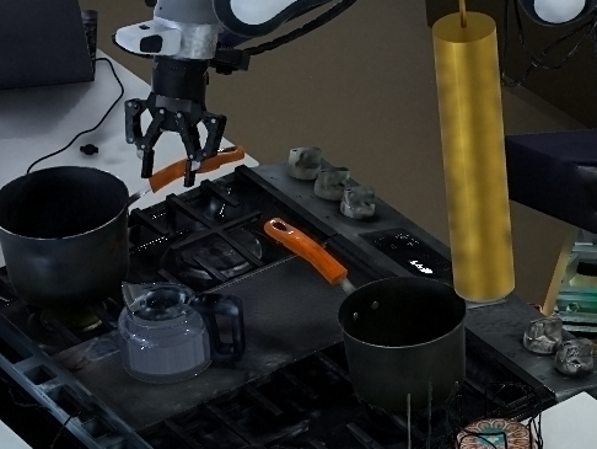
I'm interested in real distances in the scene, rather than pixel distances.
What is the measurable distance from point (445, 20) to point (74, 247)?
138.5 centimetres

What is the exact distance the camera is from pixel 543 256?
248.00 inches

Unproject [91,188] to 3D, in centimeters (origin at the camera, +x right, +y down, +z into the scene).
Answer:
(-29.1, -5.0, 464.6)

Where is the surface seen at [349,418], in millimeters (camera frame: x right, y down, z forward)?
(68, 257, 4376)

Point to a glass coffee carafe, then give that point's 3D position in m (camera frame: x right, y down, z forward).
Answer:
(175, 315), at (-0.163, 0.120, 4.362)

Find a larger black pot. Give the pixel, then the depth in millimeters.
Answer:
(80, 210), 4669 millimeters

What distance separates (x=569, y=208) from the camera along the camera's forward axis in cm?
495.5

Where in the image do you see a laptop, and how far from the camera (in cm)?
(37, 28), 505.8 cm

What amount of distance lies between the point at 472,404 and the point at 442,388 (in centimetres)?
11.4

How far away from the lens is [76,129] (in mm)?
5048

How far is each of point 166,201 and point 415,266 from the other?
410 millimetres

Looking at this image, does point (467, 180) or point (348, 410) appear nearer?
point (467, 180)

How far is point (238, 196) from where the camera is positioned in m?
4.851

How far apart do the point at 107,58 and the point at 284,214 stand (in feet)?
1.930

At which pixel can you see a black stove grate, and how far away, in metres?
(214, 412), 4.328 metres

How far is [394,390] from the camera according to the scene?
4.264 metres

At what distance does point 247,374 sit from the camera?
4.402 metres

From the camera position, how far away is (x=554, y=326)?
443.3 centimetres

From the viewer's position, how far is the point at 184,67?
4.394 meters

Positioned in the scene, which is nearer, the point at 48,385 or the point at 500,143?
the point at 500,143
